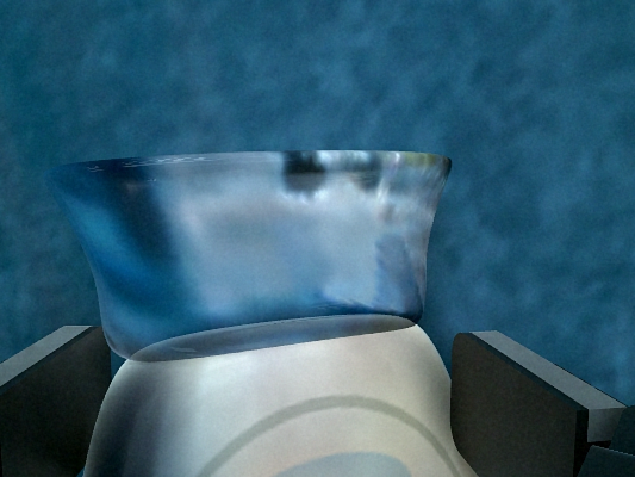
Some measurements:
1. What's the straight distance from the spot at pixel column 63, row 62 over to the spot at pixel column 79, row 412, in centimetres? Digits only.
8.9
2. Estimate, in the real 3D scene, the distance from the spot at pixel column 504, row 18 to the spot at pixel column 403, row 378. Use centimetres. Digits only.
9.5
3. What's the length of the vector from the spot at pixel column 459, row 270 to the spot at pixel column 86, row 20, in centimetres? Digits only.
11.1
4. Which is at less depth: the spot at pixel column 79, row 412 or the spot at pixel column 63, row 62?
spot at pixel column 79, row 412
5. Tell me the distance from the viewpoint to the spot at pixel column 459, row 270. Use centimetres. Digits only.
13.8
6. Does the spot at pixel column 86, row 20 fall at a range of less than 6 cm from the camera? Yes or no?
no
